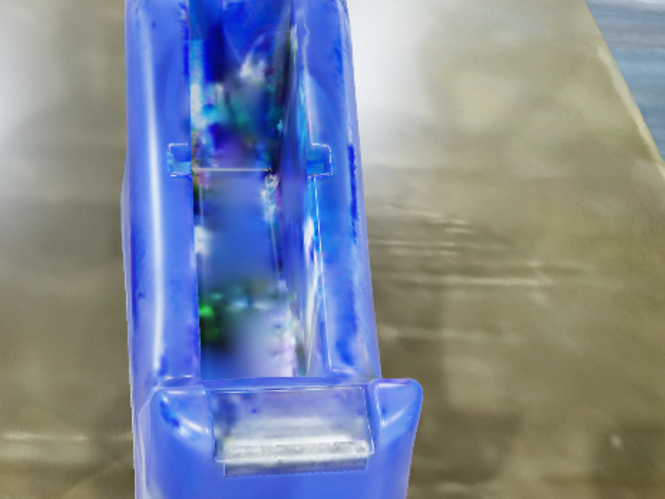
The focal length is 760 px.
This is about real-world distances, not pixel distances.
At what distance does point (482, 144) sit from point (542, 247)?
0.068 m

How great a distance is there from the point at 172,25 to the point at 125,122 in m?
0.134

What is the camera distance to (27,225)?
0.970ft

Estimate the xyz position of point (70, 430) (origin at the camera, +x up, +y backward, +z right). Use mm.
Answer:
(-58, -238, -84)

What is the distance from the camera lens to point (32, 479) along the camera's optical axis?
22.6 cm

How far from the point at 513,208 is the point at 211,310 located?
15.9 centimetres

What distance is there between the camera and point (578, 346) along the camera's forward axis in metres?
0.293

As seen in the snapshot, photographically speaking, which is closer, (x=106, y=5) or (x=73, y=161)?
(x=73, y=161)

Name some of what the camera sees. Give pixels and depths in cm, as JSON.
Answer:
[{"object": "blue tape dispenser", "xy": [234, 425], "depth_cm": 13.6}]

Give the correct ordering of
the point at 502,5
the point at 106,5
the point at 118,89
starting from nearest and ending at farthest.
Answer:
the point at 118,89
the point at 106,5
the point at 502,5

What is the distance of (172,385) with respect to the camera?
177 millimetres

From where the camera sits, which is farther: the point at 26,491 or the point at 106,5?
the point at 106,5

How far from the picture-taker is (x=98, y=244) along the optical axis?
0.965ft

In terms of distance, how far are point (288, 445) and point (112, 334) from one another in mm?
150

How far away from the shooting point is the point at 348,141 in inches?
8.66

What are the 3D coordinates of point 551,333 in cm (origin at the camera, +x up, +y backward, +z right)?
(-3.2, -29.5, 8.4)

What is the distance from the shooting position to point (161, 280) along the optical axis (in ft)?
0.627

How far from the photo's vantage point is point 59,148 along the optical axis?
32.9cm
